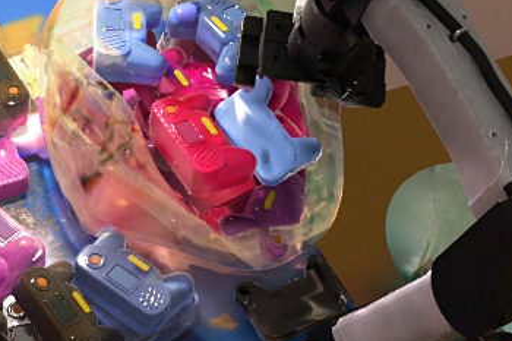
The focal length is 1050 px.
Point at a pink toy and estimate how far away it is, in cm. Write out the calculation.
Position in the image: (198, 145)
Edges: (166, 97), (231, 187)
Size in pixels = sqrt((231 - 166)^2 + (187 - 97)^2) = 111 px
True size ≈ 11.7 cm
Distance from the camera = focal length * true size / size in pixels = 1050 * 11.7 / 111 = 110.7 cm
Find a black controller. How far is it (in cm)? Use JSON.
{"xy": [290, 318], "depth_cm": 113.4}
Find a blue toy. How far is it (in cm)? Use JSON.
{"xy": [139, 63], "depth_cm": 111.3}
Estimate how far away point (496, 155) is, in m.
0.703
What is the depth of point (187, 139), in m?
1.075
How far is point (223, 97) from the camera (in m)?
1.194
